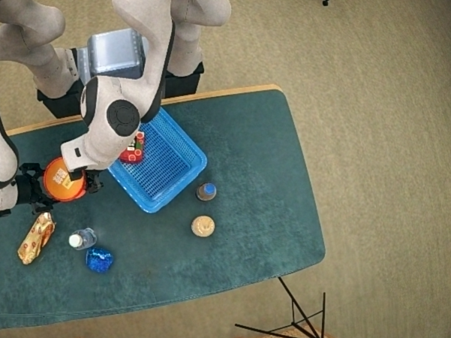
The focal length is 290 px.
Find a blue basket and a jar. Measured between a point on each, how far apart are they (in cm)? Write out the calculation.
Blue basket: at (133, 192), depth ≈ 90.7 cm
Jar: at (202, 226), depth ≈ 92.1 cm
Difference across the image ≈ 24.1 cm
Depth difference = 92.1 − 90.7 = 1.4 cm
Distance = √(difference across the image² + depth difference²) = √(24.1² + 1.4²) = 24.1 cm
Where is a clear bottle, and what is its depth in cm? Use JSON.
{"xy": [85, 236], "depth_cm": 83.4}
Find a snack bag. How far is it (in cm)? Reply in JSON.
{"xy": [34, 239], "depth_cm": 88.9}
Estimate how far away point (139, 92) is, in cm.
61.3
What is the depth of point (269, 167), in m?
1.088
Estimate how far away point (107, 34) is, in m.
1.103
